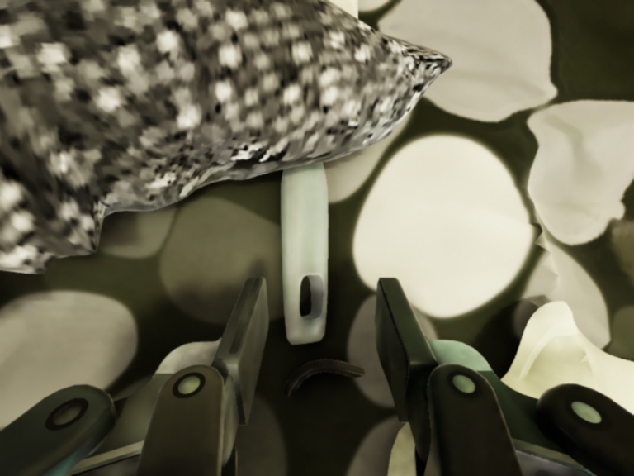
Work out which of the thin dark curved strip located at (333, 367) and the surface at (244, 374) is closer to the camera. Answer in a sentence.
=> Checking the thin dark curved strip located at (333, 367) against the surface at (244, 374), the one with less depth is the surface at (244, 374).
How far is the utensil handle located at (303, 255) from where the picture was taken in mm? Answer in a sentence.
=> The distance from the camera to the utensil handle located at (303, 255) comes out to 135 millimetres.
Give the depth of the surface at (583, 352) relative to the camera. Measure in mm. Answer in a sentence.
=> In camera coordinates, the surface at (583, 352) has a depth of 106 millimetres.
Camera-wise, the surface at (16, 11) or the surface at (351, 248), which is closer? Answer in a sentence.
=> Measured from the camera, the closer of the surface at (16, 11) and the surface at (351, 248) is the surface at (16, 11).
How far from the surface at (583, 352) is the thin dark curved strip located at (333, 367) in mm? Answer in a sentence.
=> The direct distance between the thin dark curved strip located at (333, 367) and the surface at (583, 352) works out to 94 millimetres.
